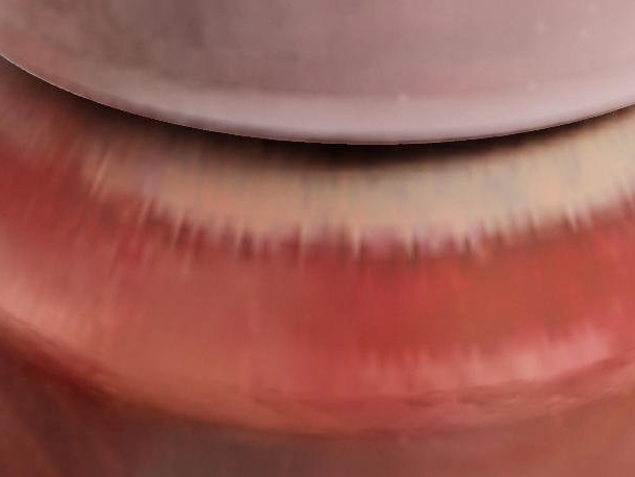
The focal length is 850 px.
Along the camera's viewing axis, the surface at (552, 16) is 36 millimeters out.
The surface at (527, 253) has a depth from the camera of 41 millimeters.
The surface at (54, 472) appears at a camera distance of 51 millimeters.
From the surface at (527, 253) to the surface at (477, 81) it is 9 millimeters.
